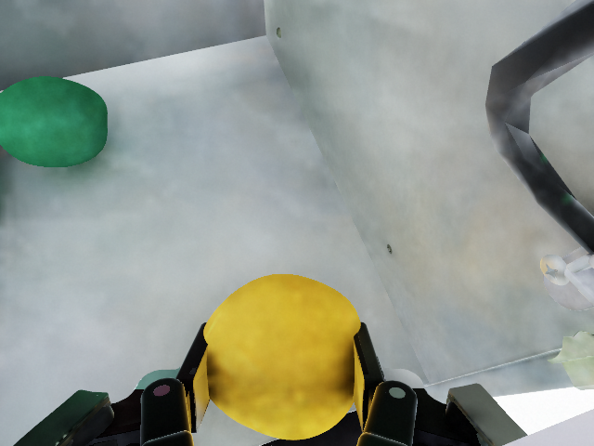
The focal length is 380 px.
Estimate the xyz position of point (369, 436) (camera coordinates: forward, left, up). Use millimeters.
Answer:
(88, -17, -50)

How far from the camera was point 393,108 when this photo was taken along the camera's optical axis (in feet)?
0.467

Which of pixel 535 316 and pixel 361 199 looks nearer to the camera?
pixel 535 316

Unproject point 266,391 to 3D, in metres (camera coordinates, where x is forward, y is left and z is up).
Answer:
(0.123, 0.010, -0.055)

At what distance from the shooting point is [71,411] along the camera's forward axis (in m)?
0.100

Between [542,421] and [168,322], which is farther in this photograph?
[542,421]

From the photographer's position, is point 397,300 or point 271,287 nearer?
point 271,287

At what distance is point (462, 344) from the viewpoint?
0.143 meters

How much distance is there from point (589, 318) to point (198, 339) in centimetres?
11.7

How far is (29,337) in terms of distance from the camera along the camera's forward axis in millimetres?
196

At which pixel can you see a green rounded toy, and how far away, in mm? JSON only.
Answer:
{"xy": [50, 110], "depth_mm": 197}

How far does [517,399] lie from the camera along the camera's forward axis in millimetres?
752

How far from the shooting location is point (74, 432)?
0.308 ft

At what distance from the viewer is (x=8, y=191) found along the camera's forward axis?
0.238m

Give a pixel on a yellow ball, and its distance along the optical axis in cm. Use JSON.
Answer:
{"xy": [258, 358], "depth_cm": 12.4}

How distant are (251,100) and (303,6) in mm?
84

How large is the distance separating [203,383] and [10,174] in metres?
0.212

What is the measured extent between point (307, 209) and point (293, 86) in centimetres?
10.0

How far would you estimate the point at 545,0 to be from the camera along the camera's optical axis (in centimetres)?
7.3
